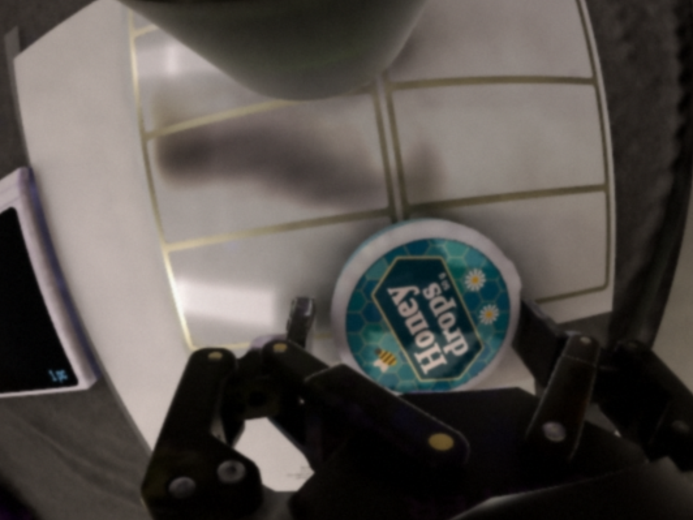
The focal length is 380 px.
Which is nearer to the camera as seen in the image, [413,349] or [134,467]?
[413,349]

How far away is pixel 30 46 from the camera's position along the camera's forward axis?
132 mm

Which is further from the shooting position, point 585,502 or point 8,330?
point 8,330

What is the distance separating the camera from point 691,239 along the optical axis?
0.15 metres

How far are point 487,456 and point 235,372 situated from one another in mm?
69

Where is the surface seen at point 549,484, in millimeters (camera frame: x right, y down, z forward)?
(41, 44, 60)

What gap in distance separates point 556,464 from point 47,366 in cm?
22.8

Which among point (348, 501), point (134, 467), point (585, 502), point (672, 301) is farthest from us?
point (134, 467)

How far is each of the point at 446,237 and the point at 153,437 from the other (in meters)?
0.19

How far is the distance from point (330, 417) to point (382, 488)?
29 millimetres

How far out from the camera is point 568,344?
0.358ft

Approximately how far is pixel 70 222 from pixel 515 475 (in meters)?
0.20

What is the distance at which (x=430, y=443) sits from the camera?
0.219ft

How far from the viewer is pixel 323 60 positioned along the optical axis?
0.258 ft

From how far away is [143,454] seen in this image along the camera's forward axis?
19.1cm

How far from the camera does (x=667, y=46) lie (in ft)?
0.45

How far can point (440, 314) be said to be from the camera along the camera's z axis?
14.3 cm

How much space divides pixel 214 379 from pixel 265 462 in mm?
124

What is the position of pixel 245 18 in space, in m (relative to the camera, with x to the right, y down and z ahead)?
(-0.015, -0.037, 0.049)

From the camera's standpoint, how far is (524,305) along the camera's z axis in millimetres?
147

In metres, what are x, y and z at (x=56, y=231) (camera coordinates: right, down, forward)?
(-0.148, -0.015, 0.156)

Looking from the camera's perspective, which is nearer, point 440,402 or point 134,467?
point 440,402

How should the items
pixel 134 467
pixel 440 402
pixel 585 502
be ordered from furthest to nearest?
pixel 134 467
pixel 440 402
pixel 585 502
